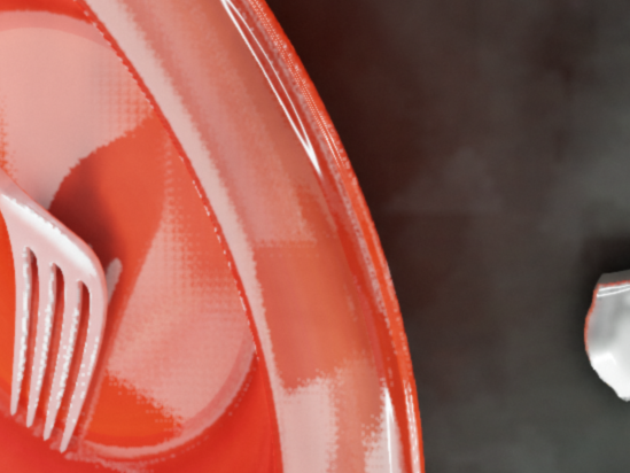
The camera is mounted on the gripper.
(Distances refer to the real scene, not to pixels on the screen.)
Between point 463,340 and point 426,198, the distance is 0.9 inches.
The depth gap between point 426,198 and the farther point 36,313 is 1.7 inches.
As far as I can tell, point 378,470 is 3.3 inches from the camera.
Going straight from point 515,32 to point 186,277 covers 2.8 inches.
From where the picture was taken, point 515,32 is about 4.5 inches away.
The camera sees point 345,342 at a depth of 3.2 inches.
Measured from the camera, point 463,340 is 5.2 inches away.
